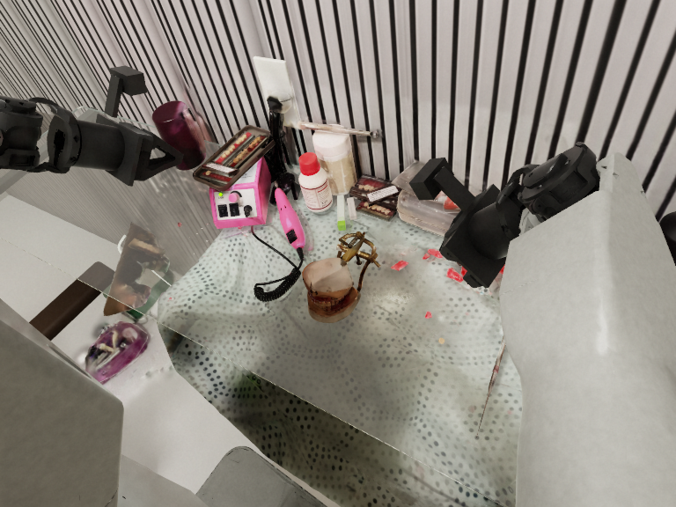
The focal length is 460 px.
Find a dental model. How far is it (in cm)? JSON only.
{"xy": [335, 286], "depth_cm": 57.7}
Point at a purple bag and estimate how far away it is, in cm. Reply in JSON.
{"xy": [125, 347], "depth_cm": 152.2}
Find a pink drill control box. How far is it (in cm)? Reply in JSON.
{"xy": [238, 202], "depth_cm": 74.5}
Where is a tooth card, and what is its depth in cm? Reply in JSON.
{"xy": [252, 148], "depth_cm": 78.3}
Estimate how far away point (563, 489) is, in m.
0.238
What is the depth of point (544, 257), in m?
0.331
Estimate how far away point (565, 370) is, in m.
0.276
